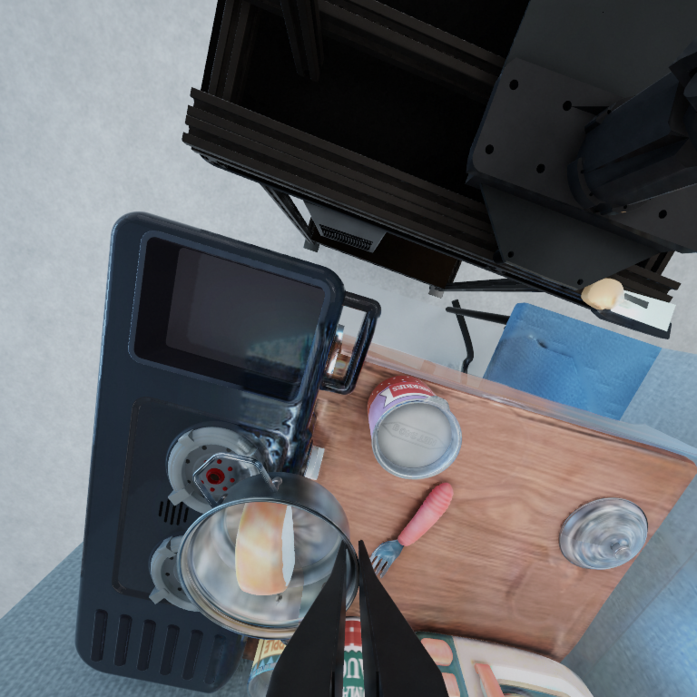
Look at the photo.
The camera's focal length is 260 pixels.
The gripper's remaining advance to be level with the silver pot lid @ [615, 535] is 11.4 cm.
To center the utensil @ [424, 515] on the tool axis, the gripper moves 7.3 cm right and 3.5 cm down.
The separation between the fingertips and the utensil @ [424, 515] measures 13.4 cm.
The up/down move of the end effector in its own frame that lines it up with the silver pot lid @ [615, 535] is 5.8 cm down.
